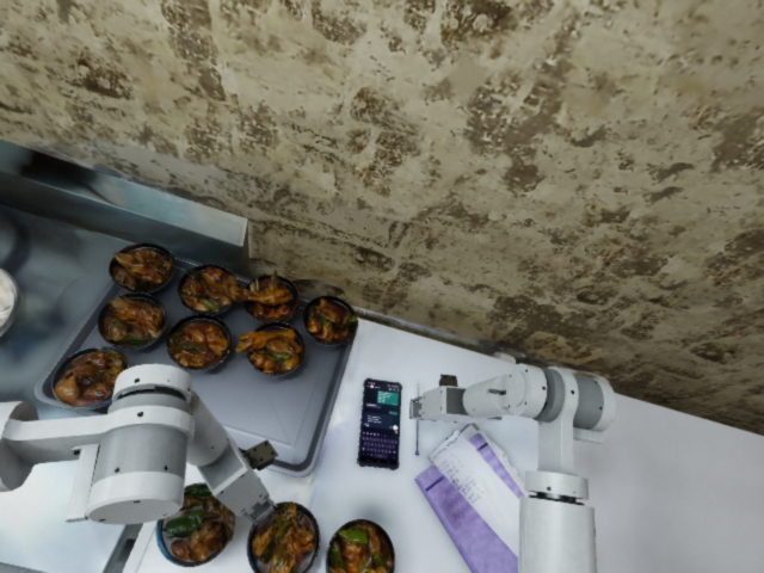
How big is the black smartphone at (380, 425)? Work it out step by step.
Real size ~ 16.0 cm
Endpoints: (377, 467), (384, 380)
Apparent size = sqrt((384 - 377)**2 + (467 - 380)**2) = 87 px
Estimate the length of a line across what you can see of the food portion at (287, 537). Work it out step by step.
Real size ~ 9.9 cm
Endpoints: (250, 537), (317, 537)
Apparent size = 317 - 250 = 67 px
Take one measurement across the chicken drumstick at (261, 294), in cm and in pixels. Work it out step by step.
Real size ~ 10.6 cm
Endpoints: (233, 294), (290, 294)
Apparent size = 290 - 233 = 57 px
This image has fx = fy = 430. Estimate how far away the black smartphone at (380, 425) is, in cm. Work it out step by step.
Distance from the camera = focal length * real size / apparent size = 430 * 16.0 / 87 = 79.1 cm
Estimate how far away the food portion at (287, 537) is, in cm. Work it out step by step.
Distance from the camera = focal length * real size / apparent size = 430 * 9.9 / 67 = 63.5 cm
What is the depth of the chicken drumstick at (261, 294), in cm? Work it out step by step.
Distance from the camera = focal length * real size / apparent size = 430 * 10.6 / 57 = 80.0 cm
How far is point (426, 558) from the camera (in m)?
0.730
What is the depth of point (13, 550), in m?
0.615
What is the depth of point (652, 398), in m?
1.107
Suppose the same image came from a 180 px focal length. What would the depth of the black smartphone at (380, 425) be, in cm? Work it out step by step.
Distance from the camera = focal length * real size / apparent size = 180 * 16.0 / 87 = 33.1 cm
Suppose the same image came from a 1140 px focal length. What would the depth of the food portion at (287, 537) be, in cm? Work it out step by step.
Distance from the camera = focal length * real size / apparent size = 1140 * 9.9 / 67 = 168.4 cm
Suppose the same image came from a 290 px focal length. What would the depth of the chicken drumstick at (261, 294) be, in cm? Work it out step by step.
Distance from the camera = focal length * real size / apparent size = 290 * 10.6 / 57 = 53.9 cm
